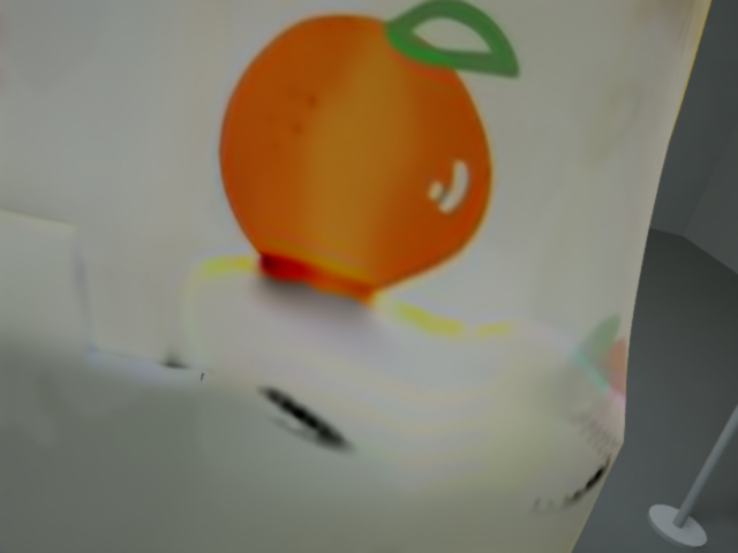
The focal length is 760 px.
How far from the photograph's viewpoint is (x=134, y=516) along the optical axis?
54.1 centimetres

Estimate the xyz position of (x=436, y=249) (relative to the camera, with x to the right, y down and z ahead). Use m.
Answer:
(0.040, -0.016, 0.455)

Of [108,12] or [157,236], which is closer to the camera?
[108,12]

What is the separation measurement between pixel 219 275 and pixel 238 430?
0.367 ft

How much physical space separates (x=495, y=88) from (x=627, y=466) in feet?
6.013

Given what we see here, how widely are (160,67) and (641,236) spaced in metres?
0.321

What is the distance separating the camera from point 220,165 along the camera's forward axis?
0.447 meters

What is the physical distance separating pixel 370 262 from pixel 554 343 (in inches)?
5.17

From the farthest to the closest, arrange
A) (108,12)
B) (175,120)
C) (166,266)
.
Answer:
(166,266) > (175,120) > (108,12)

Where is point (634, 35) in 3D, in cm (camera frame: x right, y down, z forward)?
(14.5, -13.2, 41.4)

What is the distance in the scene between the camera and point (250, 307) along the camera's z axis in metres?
0.484

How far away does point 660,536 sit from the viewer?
1777 millimetres

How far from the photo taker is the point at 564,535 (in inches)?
22.18

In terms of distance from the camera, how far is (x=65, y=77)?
16.39 inches

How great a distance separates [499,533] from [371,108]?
31.3 cm

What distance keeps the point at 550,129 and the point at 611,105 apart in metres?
0.039

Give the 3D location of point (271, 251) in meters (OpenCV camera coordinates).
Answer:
(-0.060, -0.015, 0.471)

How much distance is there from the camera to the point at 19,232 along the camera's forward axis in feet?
1.468

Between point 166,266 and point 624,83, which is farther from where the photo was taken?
point 166,266

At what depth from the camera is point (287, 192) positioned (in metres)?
0.458

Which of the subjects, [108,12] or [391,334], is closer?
[108,12]

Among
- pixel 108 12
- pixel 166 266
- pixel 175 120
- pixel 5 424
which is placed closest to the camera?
pixel 108 12

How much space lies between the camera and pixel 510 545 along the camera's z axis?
1.796 feet
